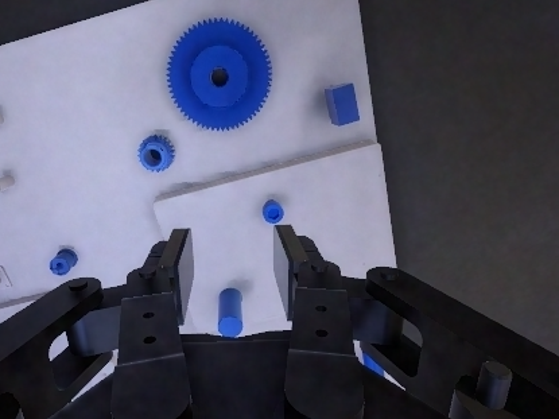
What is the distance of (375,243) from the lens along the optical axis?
274mm

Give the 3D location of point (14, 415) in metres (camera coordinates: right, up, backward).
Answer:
(-0.052, -0.040, -0.068)

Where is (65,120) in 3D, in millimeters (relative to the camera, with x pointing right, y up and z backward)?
(-137, 56, -235)

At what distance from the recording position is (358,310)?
0.366 feet

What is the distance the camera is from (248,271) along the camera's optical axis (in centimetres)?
26.8

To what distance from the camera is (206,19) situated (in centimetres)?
23.1

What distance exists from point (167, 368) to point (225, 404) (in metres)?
0.013

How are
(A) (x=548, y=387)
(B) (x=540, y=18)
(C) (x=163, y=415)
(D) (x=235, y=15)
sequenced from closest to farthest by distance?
(C) (x=163, y=415)
(A) (x=548, y=387)
(D) (x=235, y=15)
(B) (x=540, y=18)

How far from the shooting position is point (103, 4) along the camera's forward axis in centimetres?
22.6

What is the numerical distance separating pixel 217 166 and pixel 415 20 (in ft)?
0.490

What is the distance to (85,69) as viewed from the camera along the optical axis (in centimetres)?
22.8

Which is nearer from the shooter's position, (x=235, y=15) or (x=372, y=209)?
(x=235, y=15)

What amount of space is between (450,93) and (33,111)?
0.873 feet

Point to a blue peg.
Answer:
[225, 305]

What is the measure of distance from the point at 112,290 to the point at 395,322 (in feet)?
0.269

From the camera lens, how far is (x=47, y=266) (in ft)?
0.857

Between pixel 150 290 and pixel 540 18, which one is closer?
pixel 150 290

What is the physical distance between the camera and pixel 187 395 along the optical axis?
0.057 m
